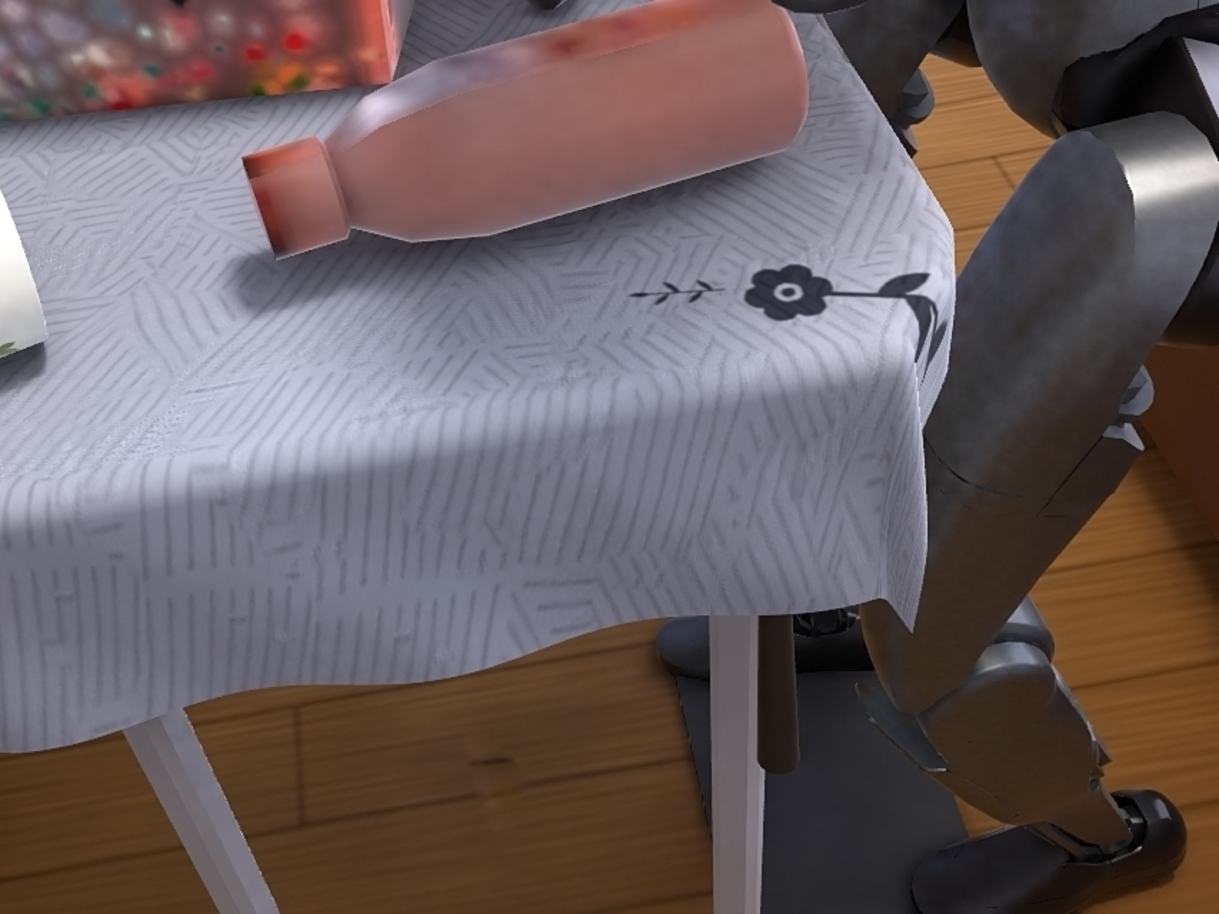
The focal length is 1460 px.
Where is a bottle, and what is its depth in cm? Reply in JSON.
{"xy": [568, 87], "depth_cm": 44.6}
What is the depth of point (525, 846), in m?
1.166
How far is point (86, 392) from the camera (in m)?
0.454
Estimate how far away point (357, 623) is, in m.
0.470
